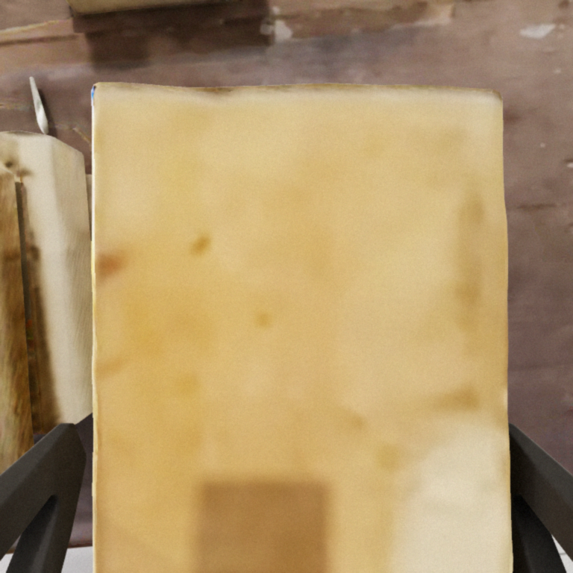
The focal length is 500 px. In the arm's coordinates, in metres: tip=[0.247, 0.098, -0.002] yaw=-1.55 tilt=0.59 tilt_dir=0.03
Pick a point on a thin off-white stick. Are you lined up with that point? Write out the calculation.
Thin off-white stick: pixel (38, 107)
Where the gripper would land: (286, 406)
Gap right in the image ~ -0.136 m
Gap up in the image ~ 0.128 m
Image right, in the arm's axes = (cos(yaw), sin(yaw)) = (cos(-1.55), sin(-1.55)) = (0.021, -1.000)
Image up, in the arm's axes = (-sin(yaw), cos(yaw)) = (1.000, 0.021)
Move = gap right * image right + gap up * image up = -0.136 * (0.021, -1.000) + 0.128 * (1.000, 0.021) = (0.125, 0.139) m
New position = tip + move = (0.247, 0.098) + (0.125, 0.139) = (0.372, 0.237) m
Distance to move = sqrt(0.125**2 + 0.139**2) = 0.187 m
Lined up (within 0.02 m)? 0.187 >= 0.02, so no
